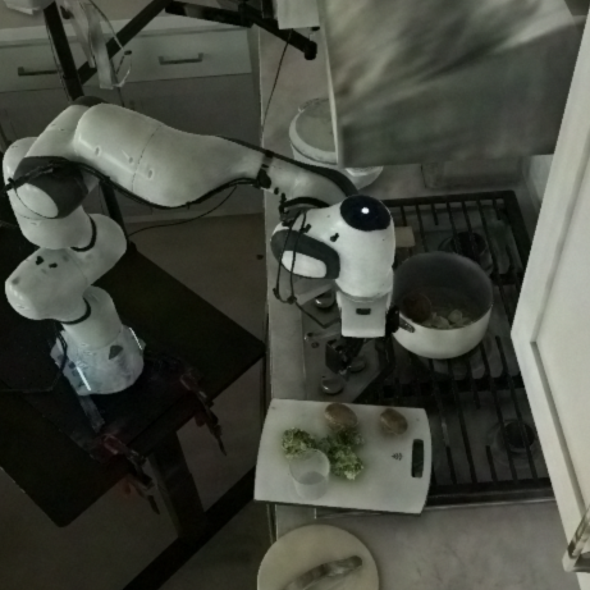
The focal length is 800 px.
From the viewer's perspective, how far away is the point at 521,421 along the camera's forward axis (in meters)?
1.439

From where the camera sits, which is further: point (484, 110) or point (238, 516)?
point (238, 516)

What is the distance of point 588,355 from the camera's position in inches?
28.66

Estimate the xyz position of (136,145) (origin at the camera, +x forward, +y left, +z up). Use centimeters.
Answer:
(113.3, 22.2, 20.8)

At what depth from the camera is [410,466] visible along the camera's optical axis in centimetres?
138.0

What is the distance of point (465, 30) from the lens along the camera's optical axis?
2.453 feet

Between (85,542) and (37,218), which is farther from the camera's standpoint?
(85,542)

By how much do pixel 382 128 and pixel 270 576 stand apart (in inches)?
33.03

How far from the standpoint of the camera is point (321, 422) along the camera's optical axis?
1.451 metres

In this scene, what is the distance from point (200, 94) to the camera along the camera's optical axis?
2.766 meters

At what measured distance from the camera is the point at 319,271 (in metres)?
1.148

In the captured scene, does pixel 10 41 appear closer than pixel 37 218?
No

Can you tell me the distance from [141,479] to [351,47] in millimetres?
1157

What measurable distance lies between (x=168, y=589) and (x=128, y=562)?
152 mm

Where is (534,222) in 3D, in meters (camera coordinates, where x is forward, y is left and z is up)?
(1.840, -0.551, 0.167)

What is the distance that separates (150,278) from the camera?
201.7 cm

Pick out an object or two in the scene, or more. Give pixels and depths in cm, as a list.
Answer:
- hob grate (524, 251): 171.8 cm

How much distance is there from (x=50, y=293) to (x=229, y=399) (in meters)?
1.310
